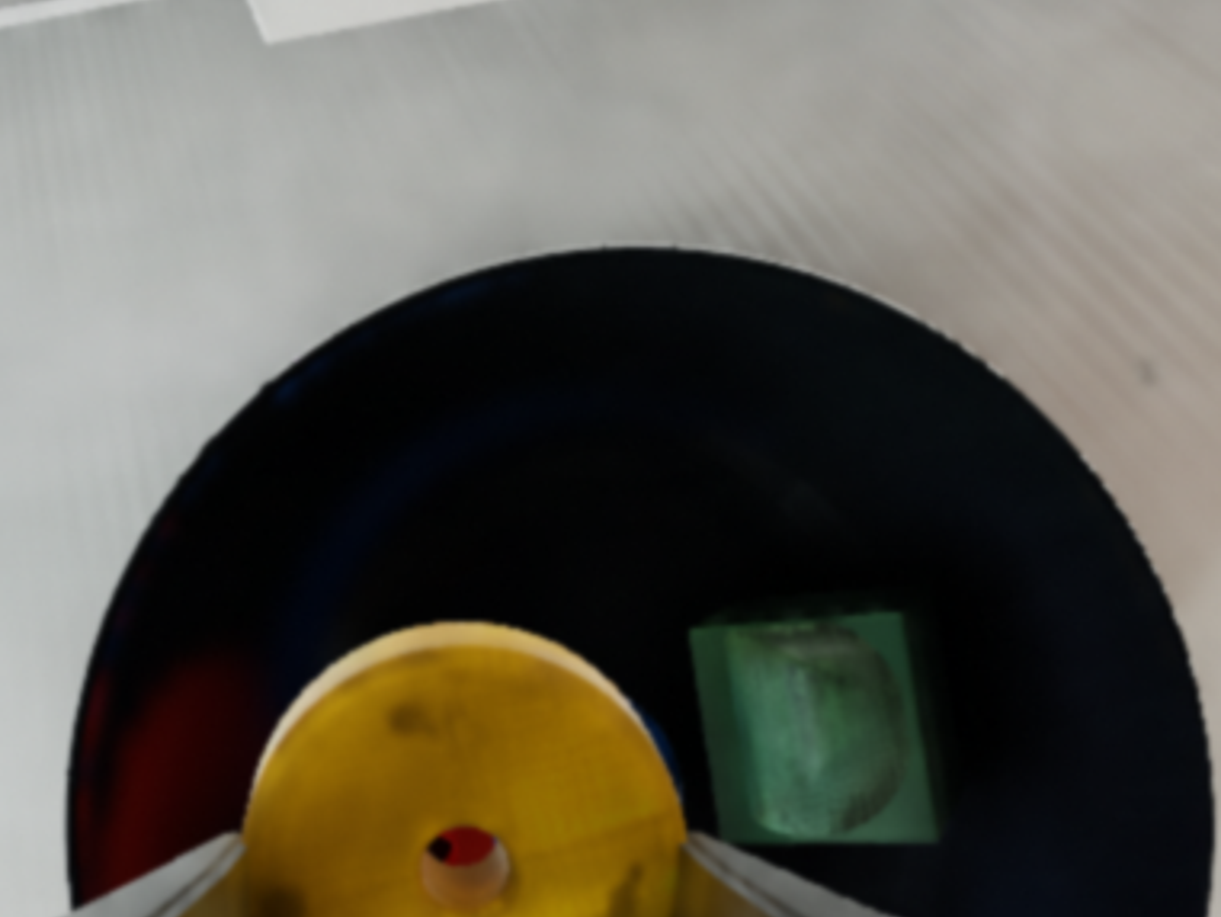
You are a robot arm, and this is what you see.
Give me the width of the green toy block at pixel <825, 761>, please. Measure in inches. About 1.7 inches across.
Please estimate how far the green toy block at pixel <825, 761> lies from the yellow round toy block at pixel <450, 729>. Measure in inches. I'd say 6.0 inches.
